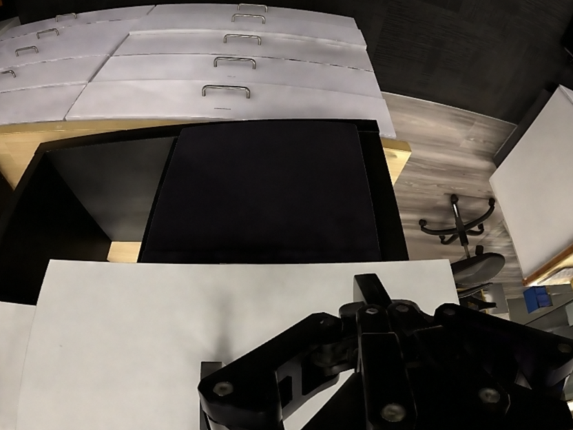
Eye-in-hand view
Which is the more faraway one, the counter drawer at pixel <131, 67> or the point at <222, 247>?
the counter drawer at pixel <131, 67>

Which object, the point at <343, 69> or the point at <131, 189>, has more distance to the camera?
the point at <343, 69>

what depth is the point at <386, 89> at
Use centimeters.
148.1 centimetres

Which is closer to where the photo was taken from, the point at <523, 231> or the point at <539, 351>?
the point at <539, 351>

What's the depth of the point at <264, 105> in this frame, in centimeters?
68.7 centimetres

